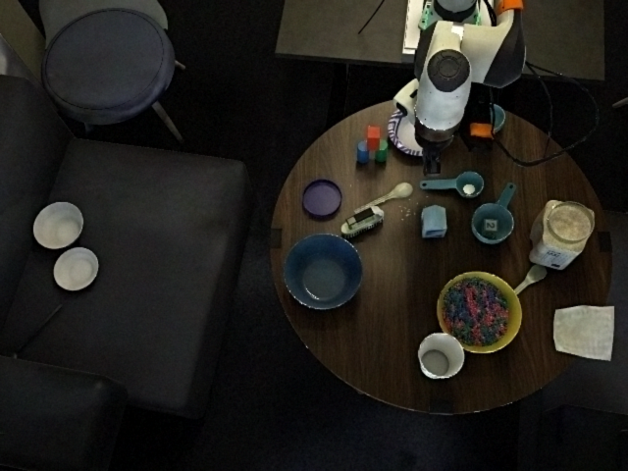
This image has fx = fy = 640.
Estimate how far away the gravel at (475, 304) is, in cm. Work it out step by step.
True span ≈ 14.6 cm
Opposite edges: (475, 276), (475, 345)
Span in pixels = 345 − 276 = 69 px
Depth = focal length × true span / span in pixels = 640 × 14.6 / 69 = 135.4 cm
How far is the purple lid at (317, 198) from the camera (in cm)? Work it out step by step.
True span ≈ 9.3 cm
Opposite edges: (302, 198), (341, 198)
Span in pixels = 341 − 302 = 39 px
Depth = focal length × true span / span in pixels = 640 × 9.3 / 39 = 152.6 cm
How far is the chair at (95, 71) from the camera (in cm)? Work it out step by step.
True span ≈ 50.8 cm
Opposite edges: (41, 71), (173, 71)
Span in pixels = 173 − 41 = 132 px
Depth = focal length × true span / span in pixels = 640 × 50.8 / 132 = 246.3 cm
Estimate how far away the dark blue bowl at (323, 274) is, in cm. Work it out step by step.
True span ≈ 17.4 cm
Opposite edges: (283, 271), (362, 271)
Span in pixels = 362 − 283 = 79 px
Depth = focal length × true span / span in pixels = 640 × 17.4 / 79 = 141.0 cm
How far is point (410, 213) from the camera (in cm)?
150.8
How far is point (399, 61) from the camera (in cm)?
195.2
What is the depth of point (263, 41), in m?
3.011
